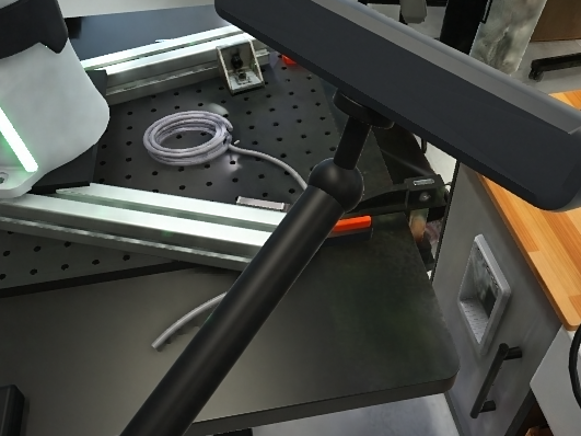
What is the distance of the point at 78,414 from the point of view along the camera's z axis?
43.3cm

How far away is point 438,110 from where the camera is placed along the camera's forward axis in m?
0.192

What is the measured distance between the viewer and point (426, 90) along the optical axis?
19.5 cm

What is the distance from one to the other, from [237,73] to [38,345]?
0.365 metres

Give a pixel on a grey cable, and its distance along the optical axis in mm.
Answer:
[199, 309], 472 mm

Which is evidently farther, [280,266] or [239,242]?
[239,242]

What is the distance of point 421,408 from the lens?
46.27 inches

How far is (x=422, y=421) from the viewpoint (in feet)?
3.796

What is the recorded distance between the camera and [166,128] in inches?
24.14

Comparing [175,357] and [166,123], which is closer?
[175,357]

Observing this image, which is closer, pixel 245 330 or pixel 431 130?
pixel 431 130

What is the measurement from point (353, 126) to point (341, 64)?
25mm

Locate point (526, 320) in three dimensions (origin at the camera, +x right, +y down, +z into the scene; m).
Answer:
(0.308, 0.133, 0.763)

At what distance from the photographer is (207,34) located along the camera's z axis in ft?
2.224

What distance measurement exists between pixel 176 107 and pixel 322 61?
46.0cm

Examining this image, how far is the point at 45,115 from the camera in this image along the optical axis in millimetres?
498

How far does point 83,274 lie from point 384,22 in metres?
0.377

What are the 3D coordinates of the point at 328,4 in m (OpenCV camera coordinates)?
(0.014, -0.079, 0.218)
